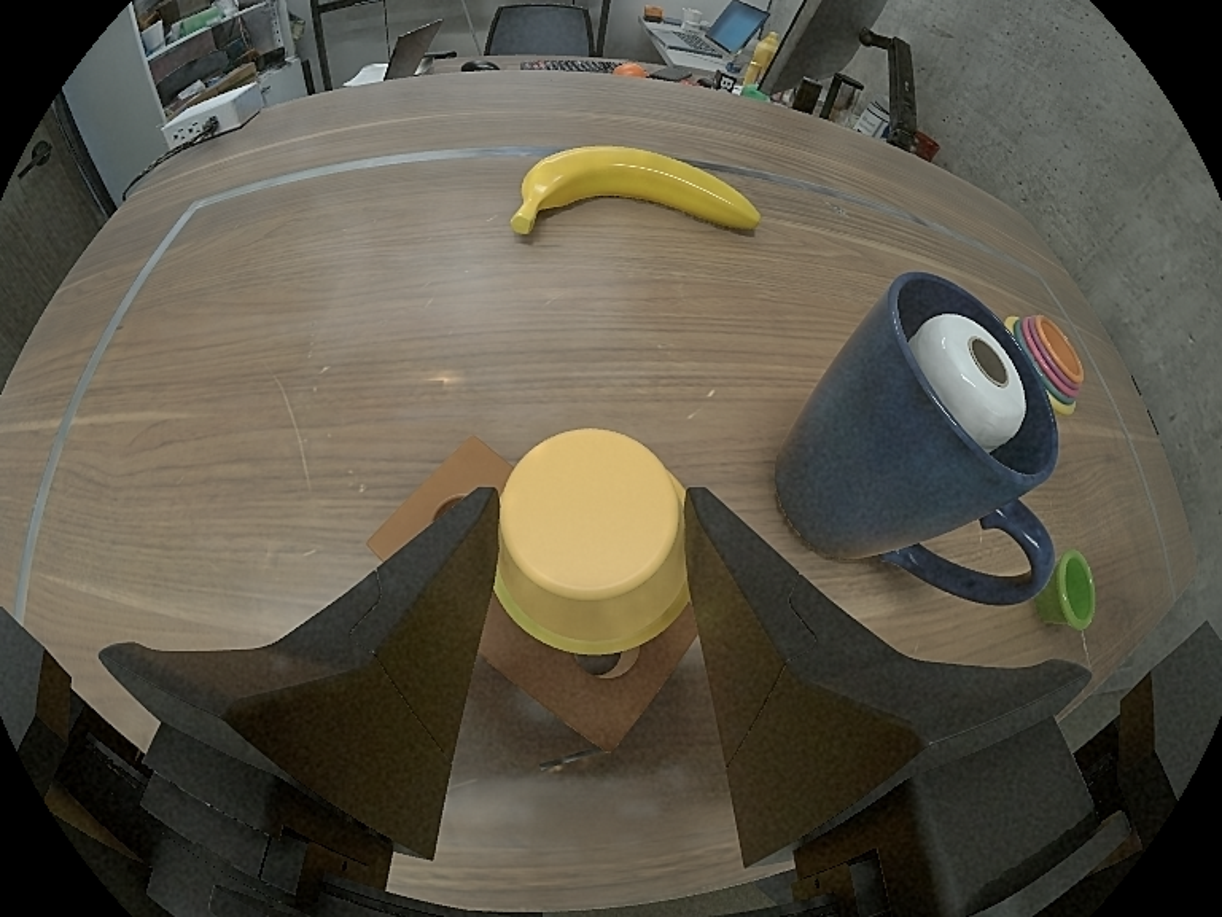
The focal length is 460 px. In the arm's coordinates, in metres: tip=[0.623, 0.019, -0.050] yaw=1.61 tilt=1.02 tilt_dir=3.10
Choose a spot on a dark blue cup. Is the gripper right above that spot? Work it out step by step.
Dark blue cup: pixel (867, 495)
Where the gripper would land: (576, 555)
Error right in the picture ≈ 0.092 m
Error up in the picture ≈ 0.013 m
Picture right, in the arm's axes = (cos(yaw), sin(yaw)) = (cos(1.61), sin(1.61)) = (-0.039, 0.999)
Picture up, in the arm's axes = (-sin(yaw), cos(yaw)) = (-0.999, -0.039)
Move = error right × picture right + error up × picture up = 0.092 × (-0.039, 0.999) + 0.013 × (-0.999, -0.039) = (-0.017, 0.091) m
New position = tip + move = (0.623, 0.019) + (-0.017, 0.091) = (0.606, 0.110) m
Length of the move = √((-0.017)² + 0.091²) = 0.093 m
Lined up (within 0.02 m)? 0.093 ≥ 0.02, so no
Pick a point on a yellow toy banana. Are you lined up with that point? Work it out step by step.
Yellow toy banana: pixel (592, 172)
Where the gripper would land: (576, 555)
Error right in the picture ≈ 0.000 m
Error up in the picture ≈ 0.248 m
Picture right, in the arm's axes = (cos(yaw), sin(yaw)) = (cos(1.61), sin(1.61)) = (-0.039, 0.999)
Picture up, in the arm's axes = (-sin(yaw), cos(yaw)) = (-0.999, -0.039)
Move = error right × picture right + error up × picture up = 0.000 × (-0.039, 0.999) + 0.248 × (-0.999, -0.039) = (-0.248, -0.010) m
New position = tip + move = (0.623, 0.019) + (-0.248, -0.010) = (0.375, 0.009) m
Length of the move = √((-0.248)² + (-0.010)²) = 0.248 m
Lined up (within 0.02 m)? 0.248 ≥ 0.02, so no
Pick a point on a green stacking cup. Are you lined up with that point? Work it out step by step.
Green stacking cup: pixel (1065, 602)
Where the gripper would land: (576, 555)
Error right in the picture ≈ 0.274 m
Error up in the picture ≈ -0.038 m
Picture right, in the arm's axes = (cos(yaw), sin(yaw)) = (cos(1.61), sin(1.61)) = (-0.039, 0.999)
Picture up, in the arm's axes = (-sin(yaw), cos(yaw)) = (-0.999, -0.039)
Move = error right × picture right + error up × picture up = 0.274 × (-0.039, 0.999) + (-0.038) × (-0.999, -0.039) = (0.027, 0.275) m
New position = tip + move = (0.623, 0.019) + (0.027, 0.275) = (0.650, 0.294) m
Length of the move = √(0.027² + 0.275²) = 0.276 m
Lined up (within 0.02 m)? 0.276 ≥ 0.02, so no
